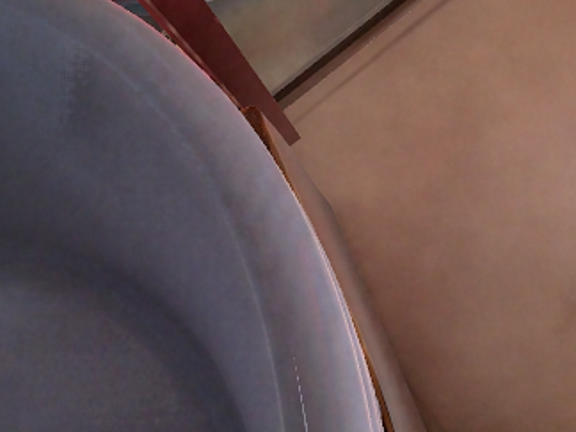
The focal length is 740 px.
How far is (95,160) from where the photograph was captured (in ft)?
0.796

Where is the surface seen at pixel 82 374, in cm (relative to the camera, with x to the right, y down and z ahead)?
(-8.0, 6.2, 28.7)

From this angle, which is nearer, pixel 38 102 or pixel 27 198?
pixel 38 102

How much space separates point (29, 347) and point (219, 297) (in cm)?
12.3

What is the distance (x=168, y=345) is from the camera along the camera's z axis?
0.926 ft

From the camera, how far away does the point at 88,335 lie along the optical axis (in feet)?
0.966

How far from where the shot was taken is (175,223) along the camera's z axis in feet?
0.723

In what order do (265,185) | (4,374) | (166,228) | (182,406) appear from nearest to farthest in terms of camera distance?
(265,185) < (166,228) < (182,406) < (4,374)

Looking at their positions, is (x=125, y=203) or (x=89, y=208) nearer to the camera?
(x=125, y=203)

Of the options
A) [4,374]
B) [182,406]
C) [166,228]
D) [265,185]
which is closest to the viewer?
[265,185]

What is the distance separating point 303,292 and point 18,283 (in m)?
0.208

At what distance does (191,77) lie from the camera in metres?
0.176

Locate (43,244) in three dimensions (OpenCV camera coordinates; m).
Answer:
(-0.101, 0.012, 0.307)

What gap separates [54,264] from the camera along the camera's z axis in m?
0.309

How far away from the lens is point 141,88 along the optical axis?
18.1cm

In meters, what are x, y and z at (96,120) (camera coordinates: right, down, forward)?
(-0.056, -0.028, 0.221)

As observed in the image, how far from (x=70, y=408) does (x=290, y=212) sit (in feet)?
0.556

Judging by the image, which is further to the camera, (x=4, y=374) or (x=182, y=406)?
(x=4, y=374)

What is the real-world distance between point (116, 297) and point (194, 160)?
5.67 inches

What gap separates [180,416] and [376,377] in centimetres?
18.9

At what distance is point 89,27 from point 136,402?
14.5 cm

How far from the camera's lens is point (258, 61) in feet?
2.613

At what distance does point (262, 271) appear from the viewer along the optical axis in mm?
147
